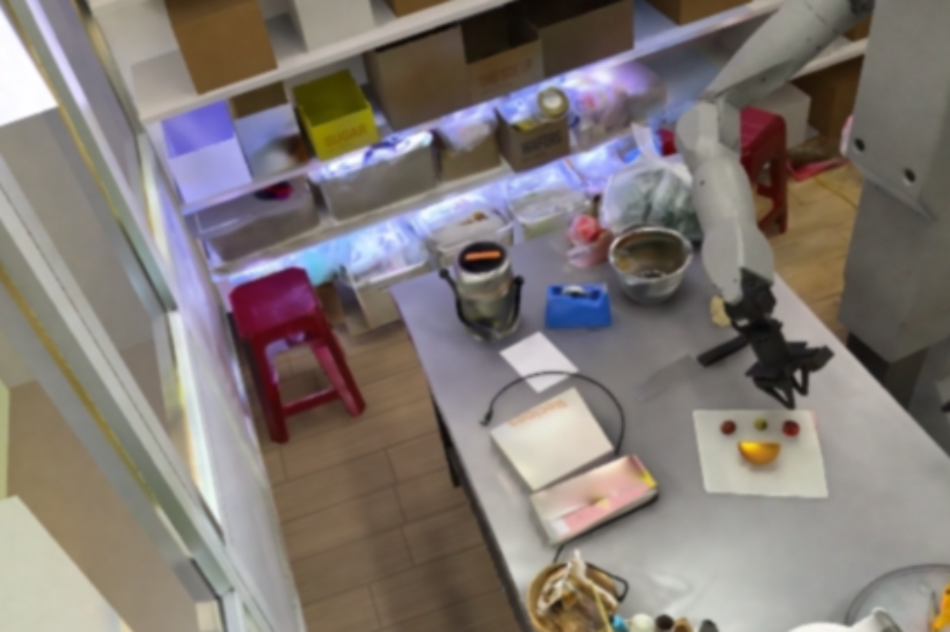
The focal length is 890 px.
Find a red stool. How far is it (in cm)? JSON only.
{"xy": [261, 306], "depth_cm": 281.2}
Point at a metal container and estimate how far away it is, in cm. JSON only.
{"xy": [650, 271], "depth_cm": 206.9}
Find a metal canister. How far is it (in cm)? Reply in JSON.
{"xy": [479, 302], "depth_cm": 194.0}
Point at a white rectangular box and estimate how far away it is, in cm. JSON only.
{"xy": [545, 456], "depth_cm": 172.7}
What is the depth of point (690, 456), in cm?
170.7
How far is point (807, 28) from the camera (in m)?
1.64
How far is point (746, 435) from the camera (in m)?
1.71
